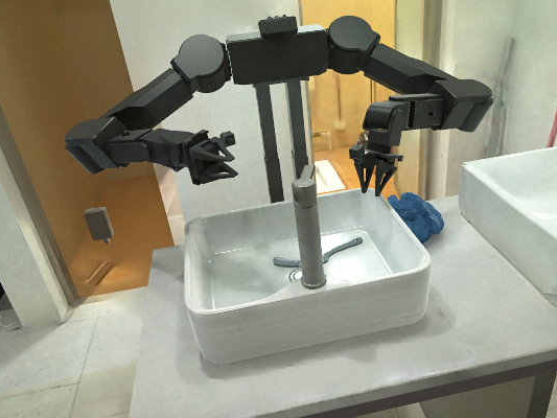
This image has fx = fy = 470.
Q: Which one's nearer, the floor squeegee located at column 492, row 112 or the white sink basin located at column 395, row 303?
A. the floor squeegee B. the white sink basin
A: B
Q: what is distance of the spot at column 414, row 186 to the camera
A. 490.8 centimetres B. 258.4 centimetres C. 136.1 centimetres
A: B
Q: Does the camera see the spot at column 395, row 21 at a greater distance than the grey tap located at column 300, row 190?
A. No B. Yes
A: B
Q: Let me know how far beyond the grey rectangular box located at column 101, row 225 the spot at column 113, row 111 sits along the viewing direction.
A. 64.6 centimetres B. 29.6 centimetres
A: A
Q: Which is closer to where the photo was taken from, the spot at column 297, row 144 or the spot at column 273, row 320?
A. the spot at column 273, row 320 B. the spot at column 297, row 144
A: A
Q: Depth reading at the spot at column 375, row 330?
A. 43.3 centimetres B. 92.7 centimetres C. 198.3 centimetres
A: B
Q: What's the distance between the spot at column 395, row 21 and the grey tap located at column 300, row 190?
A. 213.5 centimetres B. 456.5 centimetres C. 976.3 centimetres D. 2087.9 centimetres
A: A
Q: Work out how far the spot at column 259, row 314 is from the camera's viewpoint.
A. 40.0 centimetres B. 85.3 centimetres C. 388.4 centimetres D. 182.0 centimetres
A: B
